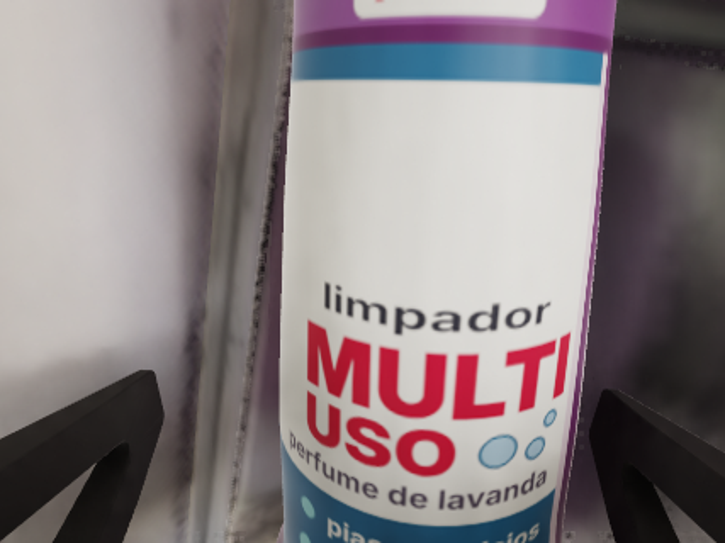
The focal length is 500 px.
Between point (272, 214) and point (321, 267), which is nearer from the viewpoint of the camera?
point (321, 267)

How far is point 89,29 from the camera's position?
0.098 meters

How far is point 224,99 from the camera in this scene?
125mm

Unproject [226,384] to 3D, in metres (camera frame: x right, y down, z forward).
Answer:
(-0.040, 0.033, 0.150)

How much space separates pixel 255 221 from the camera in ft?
0.419

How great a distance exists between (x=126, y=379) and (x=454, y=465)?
6.5 centimetres

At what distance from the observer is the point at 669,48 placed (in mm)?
100

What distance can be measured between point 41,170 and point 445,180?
0.276 ft

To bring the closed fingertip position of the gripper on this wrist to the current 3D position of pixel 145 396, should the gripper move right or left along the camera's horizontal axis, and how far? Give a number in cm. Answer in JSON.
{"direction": "left", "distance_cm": 4.7}

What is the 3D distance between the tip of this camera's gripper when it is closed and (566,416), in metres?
0.041

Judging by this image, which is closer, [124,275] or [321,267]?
[321,267]

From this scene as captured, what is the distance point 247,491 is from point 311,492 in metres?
0.087

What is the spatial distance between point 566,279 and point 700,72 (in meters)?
0.063

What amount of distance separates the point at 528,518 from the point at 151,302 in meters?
0.102

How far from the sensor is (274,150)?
119 mm

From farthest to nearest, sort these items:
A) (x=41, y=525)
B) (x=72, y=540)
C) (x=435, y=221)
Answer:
(x=41, y=525) → (x=72, y=540) → (x=435, y=221)

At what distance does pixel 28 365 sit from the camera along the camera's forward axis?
11.5 cm

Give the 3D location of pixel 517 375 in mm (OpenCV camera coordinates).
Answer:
(22, 15, 71)

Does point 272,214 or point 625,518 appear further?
point 272,214

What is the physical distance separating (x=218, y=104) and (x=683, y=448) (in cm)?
12.0

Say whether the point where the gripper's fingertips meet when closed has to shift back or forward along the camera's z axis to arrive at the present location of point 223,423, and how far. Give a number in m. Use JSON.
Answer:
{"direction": "forward", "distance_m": 0.047}

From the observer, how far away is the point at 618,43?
0.106m

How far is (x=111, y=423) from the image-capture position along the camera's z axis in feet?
0.297

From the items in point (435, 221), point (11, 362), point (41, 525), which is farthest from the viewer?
point (41, 525)

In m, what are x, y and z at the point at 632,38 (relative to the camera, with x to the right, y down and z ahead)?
(0.056, -0.049, 0.103)

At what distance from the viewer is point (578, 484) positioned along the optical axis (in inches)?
5.17

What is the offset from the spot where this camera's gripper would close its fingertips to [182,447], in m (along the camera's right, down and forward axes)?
(-0.061, 0.029, 0.056)
